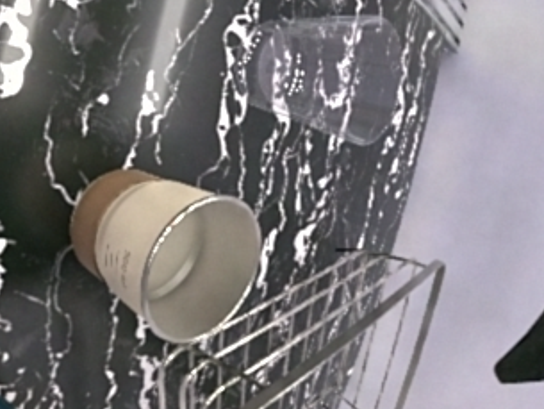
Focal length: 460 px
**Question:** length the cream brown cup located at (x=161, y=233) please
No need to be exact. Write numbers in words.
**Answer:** eleven centimetres

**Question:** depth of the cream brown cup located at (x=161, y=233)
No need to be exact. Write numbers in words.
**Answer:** twenty centimetres

